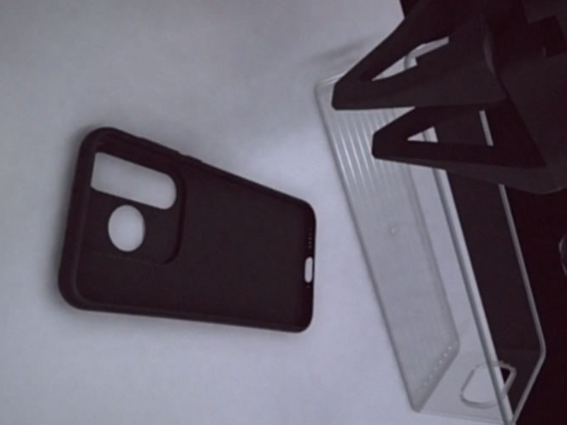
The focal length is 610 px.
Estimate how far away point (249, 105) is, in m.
0.36
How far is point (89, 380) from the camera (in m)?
0.26
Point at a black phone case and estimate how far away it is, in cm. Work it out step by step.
Location: (226, 264)
Endpoints: (182, 320), (199, 159)
Size in pixels = √((199 − 182)² + (320 − 159)²) = 162 px
Real size ≈ 7.7 cm
Depth = focal length × real size / size in pixels = 610 × 7.7 / 162 = 29.0 cm
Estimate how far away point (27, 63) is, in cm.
25.5
